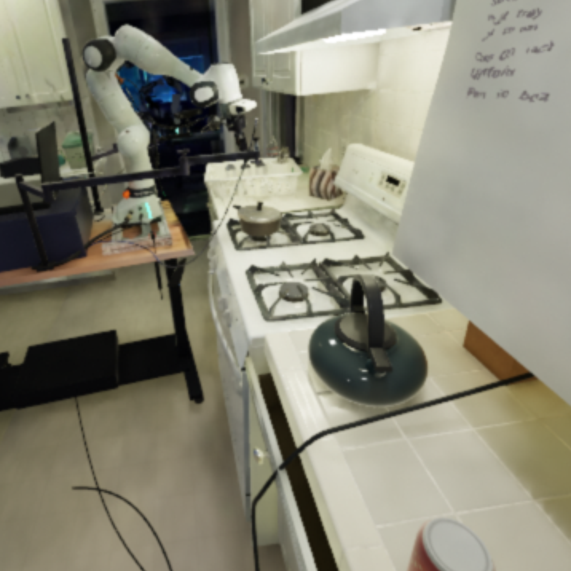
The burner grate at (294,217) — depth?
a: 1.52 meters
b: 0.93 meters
a: 1.52 meters
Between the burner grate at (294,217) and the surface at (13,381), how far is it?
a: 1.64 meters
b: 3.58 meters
a: 1.64 meters
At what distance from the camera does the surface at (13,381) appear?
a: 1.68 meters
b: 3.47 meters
a: 1.68 meters
